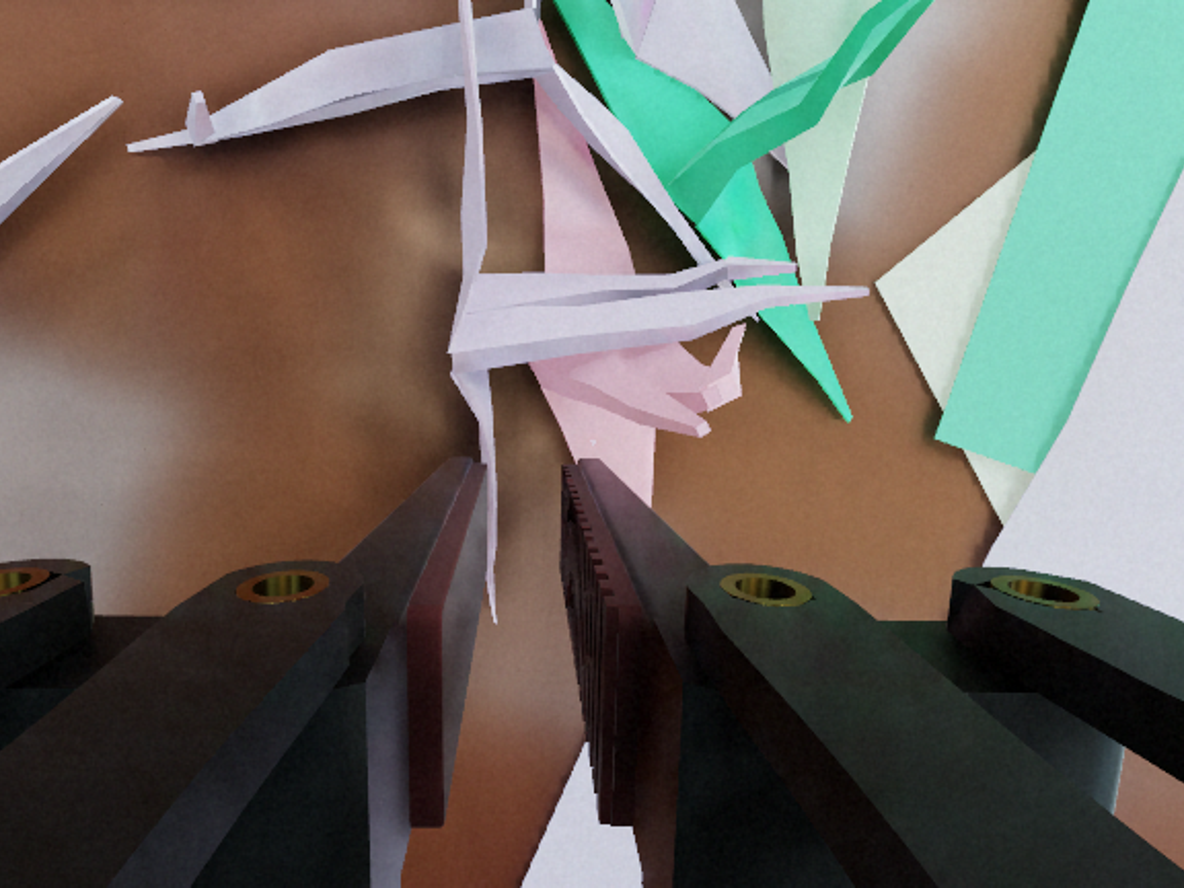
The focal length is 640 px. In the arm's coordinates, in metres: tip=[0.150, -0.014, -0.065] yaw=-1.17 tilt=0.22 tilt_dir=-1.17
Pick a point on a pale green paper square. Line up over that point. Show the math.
Pale green paper square: at (936, 280)
Spot straight below the gripper: (505, 495)
Error right in the picture: about 0.107 m
Error up in the picture: about 0.049 m
Picture right, in the arm's axes = (cos(yaw), sin(yaw)) = (cos(-1.17), sin(-1.17)) = (0.390, -0.921)
Picture up, in the arm's axes = (-sin(yaw), cos(yaw)) = (0.921, 0.390)
Move = error right * picture right + error up * picture up = 0.107 * (0.390, -0.921) + 0.049 * (0.921, 0.390) = (0.087, -0.079) m
New position = tip + move = (0.150, -0.014) + (0.087, -0.079) = (0.237, -0.093) m
Distance to move = sqrt(0.087^2 + (-0.079)^2) = 0.118 m
Lined up to begin with (within 0.02 m)? 0.118 >= 0.02, so no
